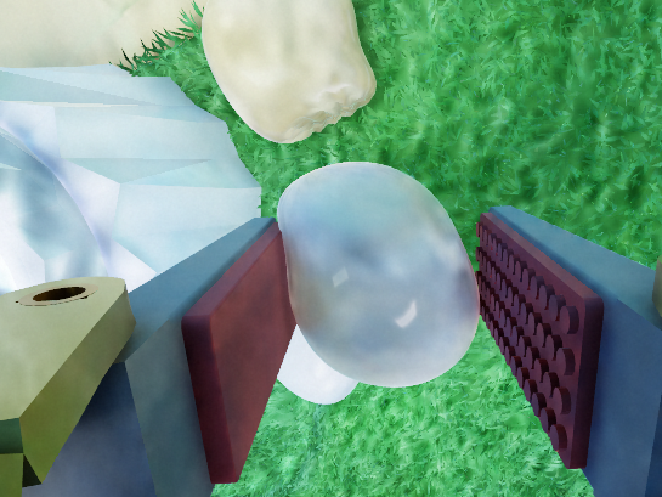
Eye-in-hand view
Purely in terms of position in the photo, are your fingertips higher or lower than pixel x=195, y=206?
Lower
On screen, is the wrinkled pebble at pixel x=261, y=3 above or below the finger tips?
Above
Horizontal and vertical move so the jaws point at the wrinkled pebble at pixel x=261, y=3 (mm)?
Left 27 millimeters / up 54 millimeters
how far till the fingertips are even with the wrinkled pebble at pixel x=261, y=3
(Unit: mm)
25 millimeters
